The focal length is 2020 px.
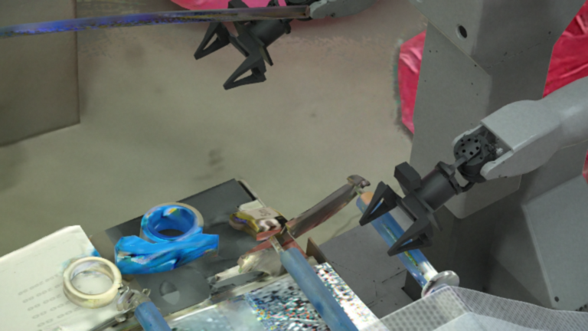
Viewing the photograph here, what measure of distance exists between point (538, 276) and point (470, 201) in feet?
1.000

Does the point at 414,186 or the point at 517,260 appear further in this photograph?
the point at 517,260

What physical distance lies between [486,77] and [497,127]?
0.680 feet

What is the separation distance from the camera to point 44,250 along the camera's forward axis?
350.0 centimetres

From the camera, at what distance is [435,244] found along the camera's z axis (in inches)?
158.60

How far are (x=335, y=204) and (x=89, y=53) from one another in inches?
63.29

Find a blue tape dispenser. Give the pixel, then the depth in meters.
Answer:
(161, 253), 3.461 meters

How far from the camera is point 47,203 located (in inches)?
182.63

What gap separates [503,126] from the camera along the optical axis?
343.0cm

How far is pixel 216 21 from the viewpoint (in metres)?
3.660

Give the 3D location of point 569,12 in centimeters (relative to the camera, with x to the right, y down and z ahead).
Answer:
(49.5, -27.4, 362.8)

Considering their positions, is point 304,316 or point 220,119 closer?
point 304,316

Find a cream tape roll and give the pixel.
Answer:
[98,263]

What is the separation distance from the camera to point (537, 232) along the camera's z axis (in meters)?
4.080

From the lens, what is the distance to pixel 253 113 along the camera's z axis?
489.2cm

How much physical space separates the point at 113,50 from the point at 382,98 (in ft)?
2.225

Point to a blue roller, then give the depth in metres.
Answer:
(145, 314), 3.304 metres

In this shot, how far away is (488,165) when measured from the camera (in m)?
3.388

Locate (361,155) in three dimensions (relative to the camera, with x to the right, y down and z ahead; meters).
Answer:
(0.162, -0.023, 4.818)

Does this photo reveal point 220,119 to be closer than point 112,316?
No

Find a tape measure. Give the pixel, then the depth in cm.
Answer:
[265, 220], 354.6 cm
